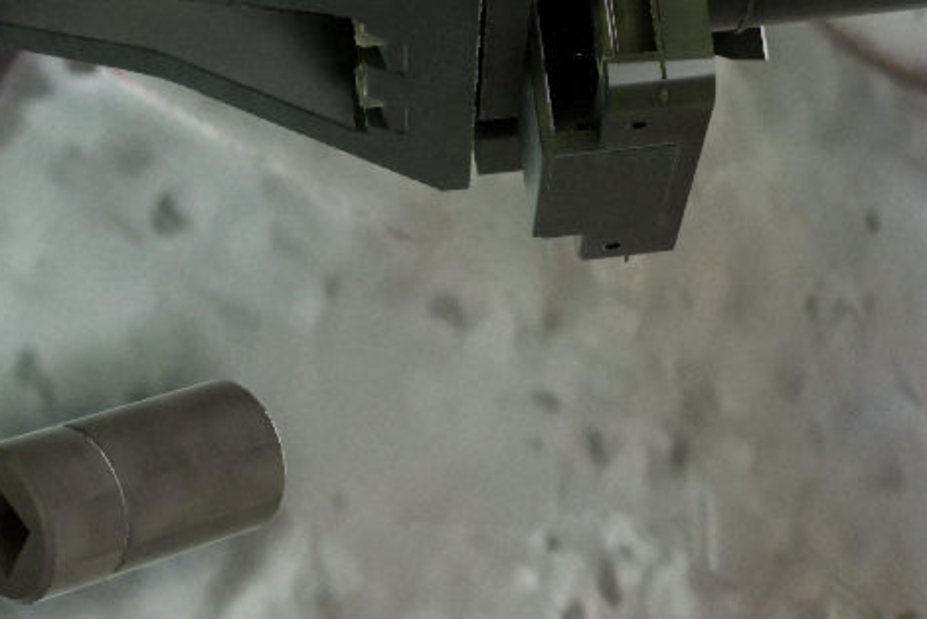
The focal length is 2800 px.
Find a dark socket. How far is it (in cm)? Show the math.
Location: (111, 507)
Edge pixels: (95, 413), (146, 565)
Span in the image = √((146 − 95)² + (565 − 413)²) = 160 px
Real span ≈ 2.2 cm
Depth = focal length × real span / span in the image = 2800 × 2.2 / 160 = 38.5 cm
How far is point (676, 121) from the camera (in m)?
0.34
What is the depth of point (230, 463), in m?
0.39
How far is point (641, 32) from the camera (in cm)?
33.7
